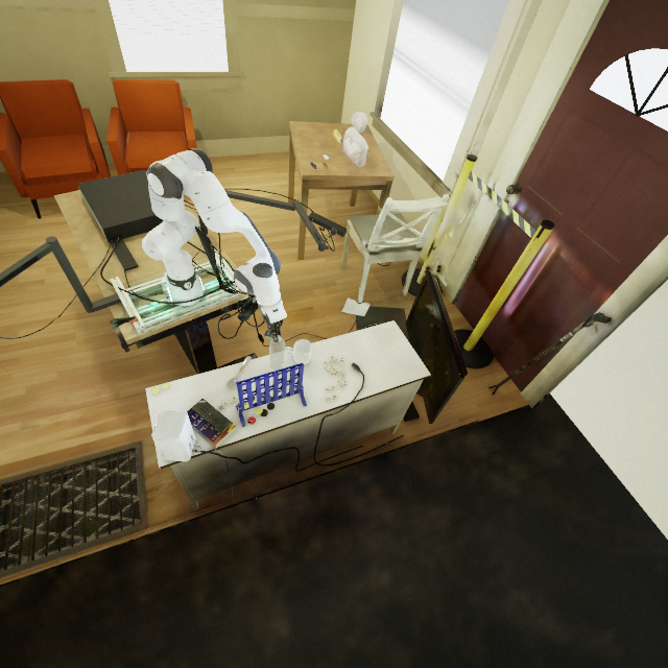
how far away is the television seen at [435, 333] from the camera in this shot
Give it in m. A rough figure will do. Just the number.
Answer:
2.3
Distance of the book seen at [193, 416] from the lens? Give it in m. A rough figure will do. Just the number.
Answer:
1.5
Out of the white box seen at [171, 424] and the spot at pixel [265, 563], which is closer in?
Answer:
white box seen at [171, 424]
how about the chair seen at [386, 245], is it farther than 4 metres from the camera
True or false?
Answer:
false
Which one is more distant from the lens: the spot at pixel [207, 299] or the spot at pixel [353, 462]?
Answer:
spot at pixel [353, 462]
